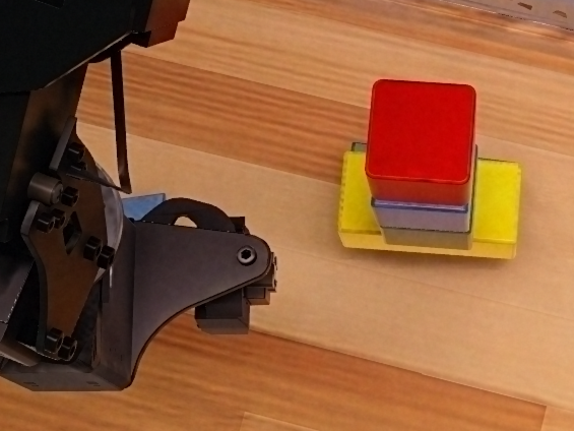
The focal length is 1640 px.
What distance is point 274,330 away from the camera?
599mm

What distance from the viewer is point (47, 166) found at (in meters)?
0.342

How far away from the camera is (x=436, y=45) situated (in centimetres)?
61.4

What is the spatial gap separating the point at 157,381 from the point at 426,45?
6.28 inches

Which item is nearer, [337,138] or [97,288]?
[97,288]

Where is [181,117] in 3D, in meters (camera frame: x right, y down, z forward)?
(-0.040, -0.037, 0.619)

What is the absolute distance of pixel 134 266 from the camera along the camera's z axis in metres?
0.443

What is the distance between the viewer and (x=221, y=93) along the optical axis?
620 mm

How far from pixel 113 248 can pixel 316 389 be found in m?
0.221

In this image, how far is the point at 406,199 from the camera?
0.478 metres

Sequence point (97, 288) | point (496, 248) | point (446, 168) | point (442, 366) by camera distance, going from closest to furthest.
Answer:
point (97, 288) → point (446, 168) → point (496, 248) → point (442, 366)

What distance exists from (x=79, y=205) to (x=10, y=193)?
3.2 cm

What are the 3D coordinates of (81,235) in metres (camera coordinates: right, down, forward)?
(-0.045, 0.004, 0.366)

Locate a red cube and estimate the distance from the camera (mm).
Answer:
(430,169), 454 mm

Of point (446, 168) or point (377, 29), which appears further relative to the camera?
point (377, 29)

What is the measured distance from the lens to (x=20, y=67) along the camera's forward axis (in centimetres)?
31.5

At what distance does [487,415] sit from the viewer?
1.916 ft

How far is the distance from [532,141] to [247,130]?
106 millimetres
